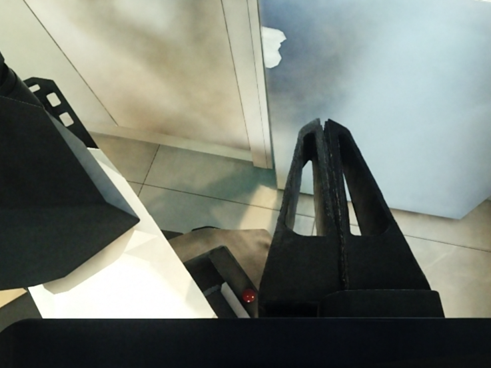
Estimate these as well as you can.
Q1. I'm aiming for the point at [112, 203]: left or right from here? Reply in plain English.
A1. In this image, the point at [112, 203] sits on the gripper's left.

Q2. Which way is the point at [92, 193] from the fingertips, left or right, and how far? Reply in plain English.
A2. The left-right offset of the point at [92, 193] with respect to the end effector is 118 mm left.

Q3. If we only count the gripper's forward direction, how far is the point at [112, 203] from the fingertips? Reply in plain English.
A3. The point at [112, 203] lies ahead of the gripper tips, along the gripper axis, by 34 mm.

